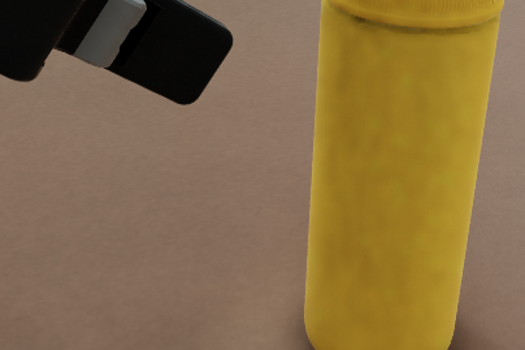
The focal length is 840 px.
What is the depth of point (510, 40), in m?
0.660
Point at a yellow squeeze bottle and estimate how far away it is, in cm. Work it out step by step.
Pixel: (386, 276)
Endpoints: (312, 183), (472, 199)
Size in pixels = √((472 - 312)² + (199 - 183)²) = 161 px
Physical size ≈ 5.8 cm
Depth = focal length · physical size / size in pixels = 840 · 5.8 / 161 = 30.3 cm
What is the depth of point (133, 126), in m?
0.485
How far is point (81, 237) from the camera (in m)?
0.385
